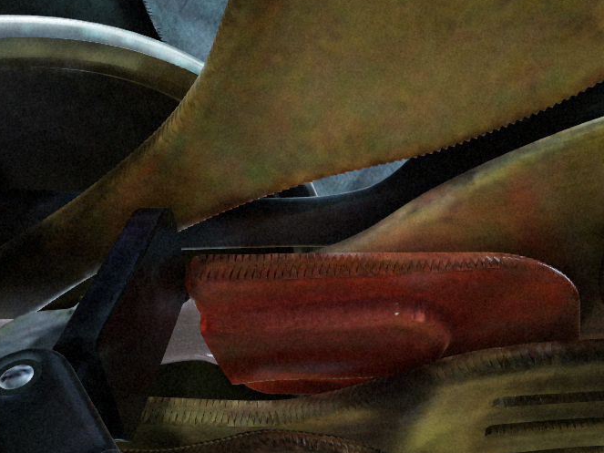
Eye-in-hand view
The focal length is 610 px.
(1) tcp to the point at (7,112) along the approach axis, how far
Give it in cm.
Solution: around 5.5cm
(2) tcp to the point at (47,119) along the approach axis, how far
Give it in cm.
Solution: around 4.6cm
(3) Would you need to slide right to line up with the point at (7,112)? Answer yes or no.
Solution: no
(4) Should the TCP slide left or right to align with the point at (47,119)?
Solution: left
